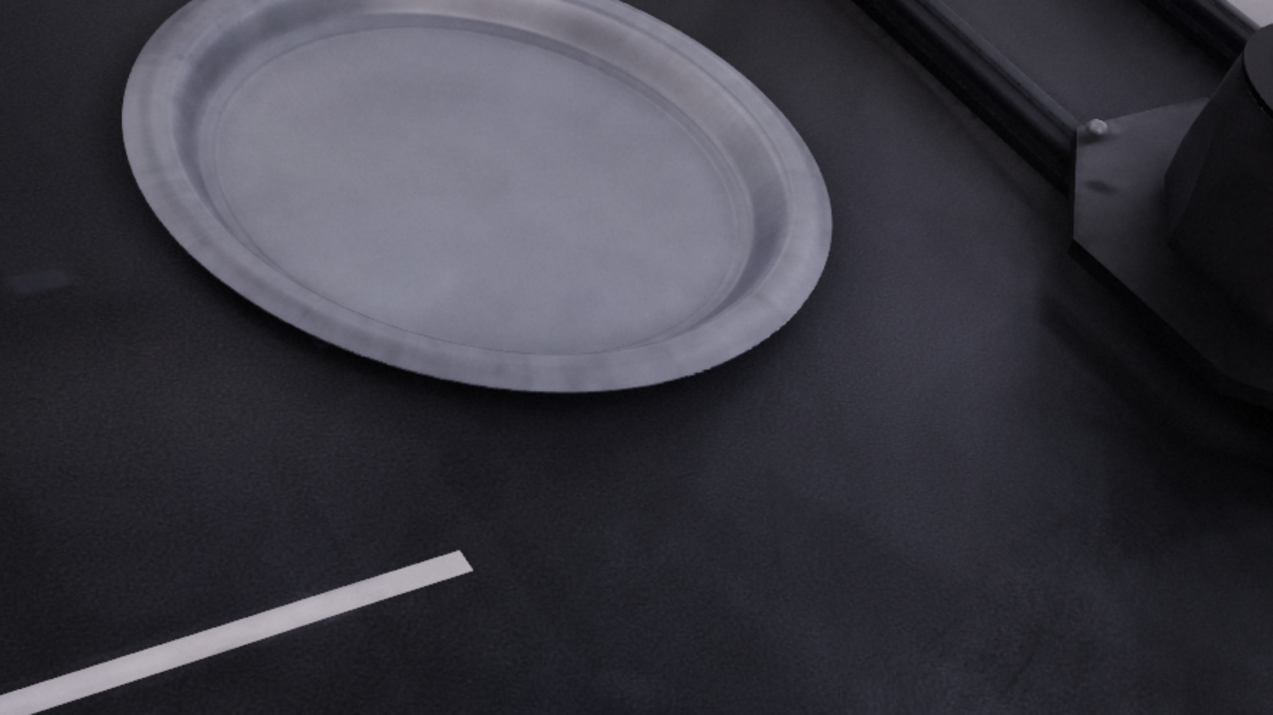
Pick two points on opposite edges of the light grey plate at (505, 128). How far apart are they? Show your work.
True size ≈ 25.8 cm
Edge pixels: (126, 85), (827, 260)
Size in the image = √((827 − 126)² + (260 − 85)²) = 723 px
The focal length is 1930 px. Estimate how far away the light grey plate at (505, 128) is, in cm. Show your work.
Distance from the camera = focal length × true size / size in the image = 1930 × 25.8 / 723 = 68.9 cm
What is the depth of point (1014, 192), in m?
0.812
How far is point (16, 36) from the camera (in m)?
0.718
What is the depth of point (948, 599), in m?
0.619
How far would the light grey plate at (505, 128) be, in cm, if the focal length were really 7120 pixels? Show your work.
Distance from the camera = focal length × true size / size in the image = 7120 × 25.8 / 723 = 254.1 cm
